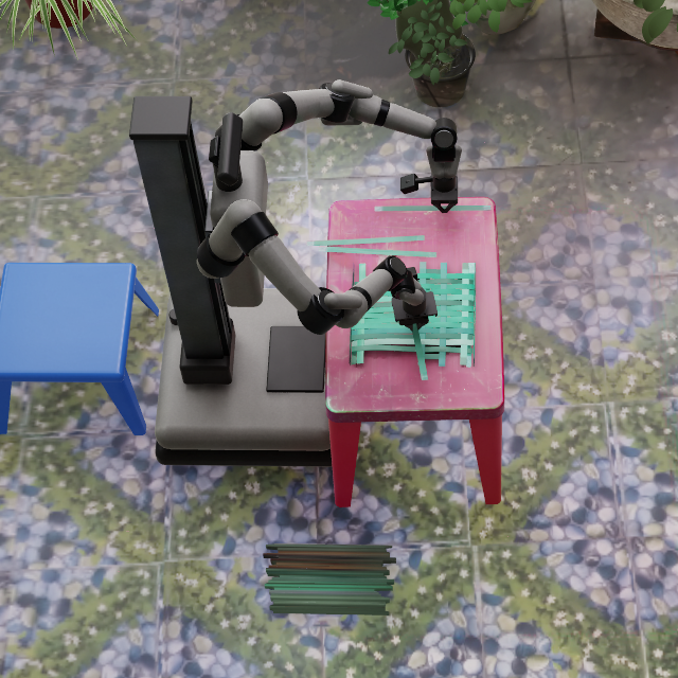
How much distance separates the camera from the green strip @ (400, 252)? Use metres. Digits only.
4.65
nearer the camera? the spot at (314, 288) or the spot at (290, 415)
spot at (314, 288)
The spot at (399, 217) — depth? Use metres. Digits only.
4.71
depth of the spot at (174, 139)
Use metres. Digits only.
3.96
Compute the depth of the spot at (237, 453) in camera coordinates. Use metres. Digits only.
4.81
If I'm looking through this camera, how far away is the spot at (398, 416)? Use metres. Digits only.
4.44
